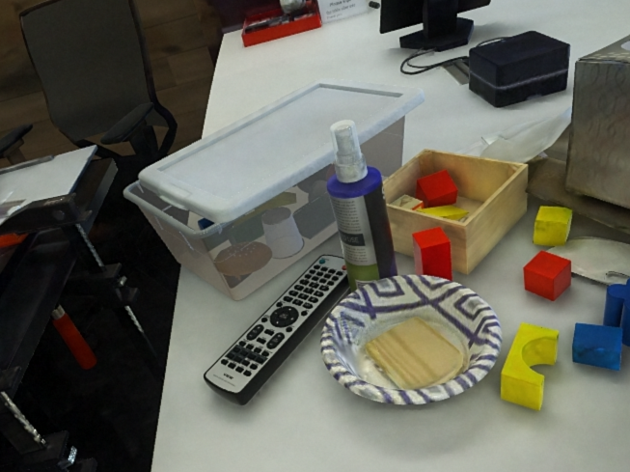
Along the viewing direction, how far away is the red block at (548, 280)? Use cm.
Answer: 46.4
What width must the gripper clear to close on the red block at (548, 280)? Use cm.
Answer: 5.0
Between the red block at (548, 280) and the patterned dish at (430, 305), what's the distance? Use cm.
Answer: 10.5
